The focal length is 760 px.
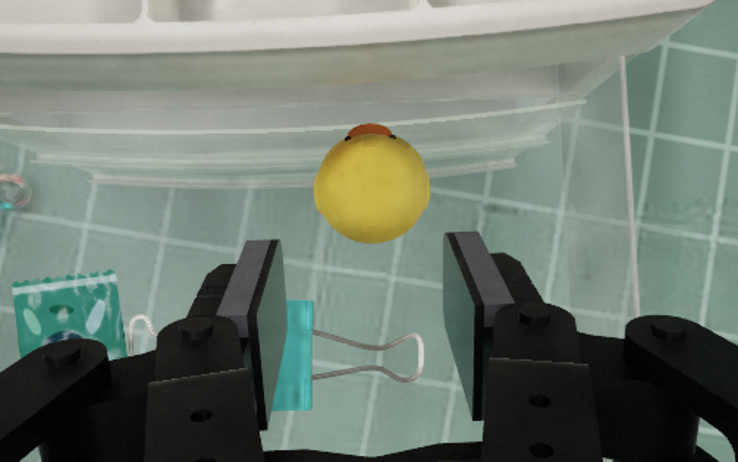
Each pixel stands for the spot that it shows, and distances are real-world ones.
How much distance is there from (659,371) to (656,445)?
1.4cm

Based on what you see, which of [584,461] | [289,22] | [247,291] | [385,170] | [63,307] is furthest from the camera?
[63,307]

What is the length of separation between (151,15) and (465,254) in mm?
84

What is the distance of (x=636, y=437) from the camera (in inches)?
4.33

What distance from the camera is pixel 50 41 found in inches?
6.19

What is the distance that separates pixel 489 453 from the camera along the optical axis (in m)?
0.077

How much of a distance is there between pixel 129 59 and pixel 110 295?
100 mm

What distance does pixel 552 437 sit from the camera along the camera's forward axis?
79 millimetres

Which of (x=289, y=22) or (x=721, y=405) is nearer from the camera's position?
(x=721, y=405)

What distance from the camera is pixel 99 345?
0.111m

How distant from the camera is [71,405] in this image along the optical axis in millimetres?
101

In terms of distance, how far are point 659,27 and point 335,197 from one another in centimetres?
9.6

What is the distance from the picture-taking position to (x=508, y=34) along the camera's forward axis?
161 millimetres

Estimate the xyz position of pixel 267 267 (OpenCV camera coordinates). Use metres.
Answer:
(-0.019, 0.007, 0.139)

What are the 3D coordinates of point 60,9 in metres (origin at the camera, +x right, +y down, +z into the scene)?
(-0.076, -0.055, 0.186)

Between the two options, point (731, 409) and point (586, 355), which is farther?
point (586, 355)

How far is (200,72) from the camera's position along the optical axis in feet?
0.570
